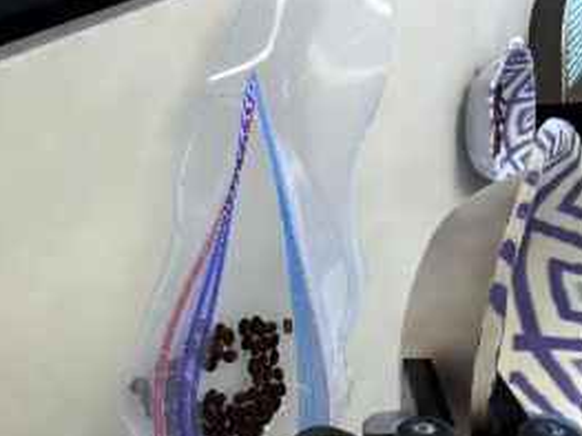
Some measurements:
| the drip tray located at [547, 21] camera distance | 71 centimeters |
| viewer distance to pixel [578, 129] | 74 centimeters |
| nearest pick (pixel [560, 43], the clear zip bag located at [275, 251]) | the clear zip bag located at [275, 251] |
| pixel [494, 248]/pixel [131, 341] farther from lens | pixel [131, 341] |
| camera-to-pixel [527, 353] distance | 25 centimeters |
| camera-to-pixel [525, 302] distance | 25 centimeters |
| real distance pixel [131, 341] to pixel [494, 248] | 18 centimeters |
